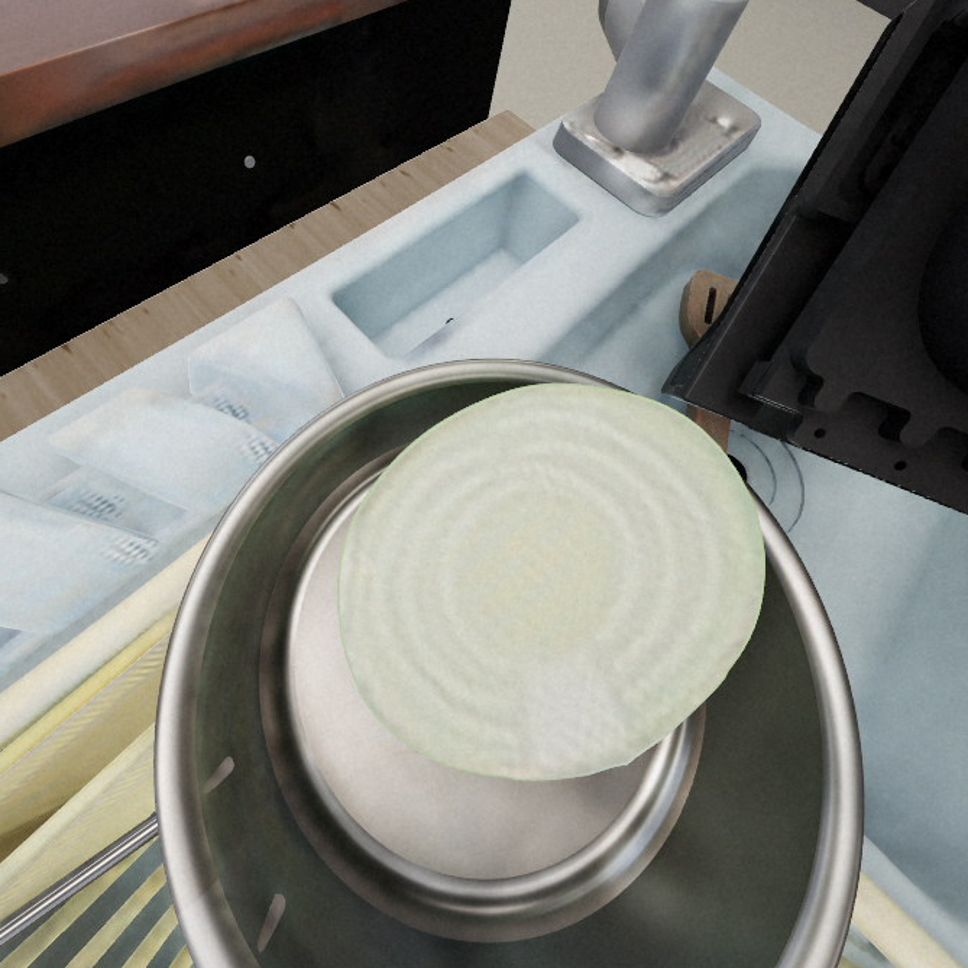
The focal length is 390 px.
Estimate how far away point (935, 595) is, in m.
0.151
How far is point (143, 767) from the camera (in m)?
0.075
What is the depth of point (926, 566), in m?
0.162
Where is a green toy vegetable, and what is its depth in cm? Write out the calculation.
Pixel: (498, 615)
Edges: (395, 734), (701, 428)
Span in pixels = sqrt((701 - 395)^2 + (734 - 428)^2) = 433 px
Actual span ≈ 6.2 cm
Distance = focal length * actual span / span in pixels = 390 * 6.2 / 433 = 5.6 cm
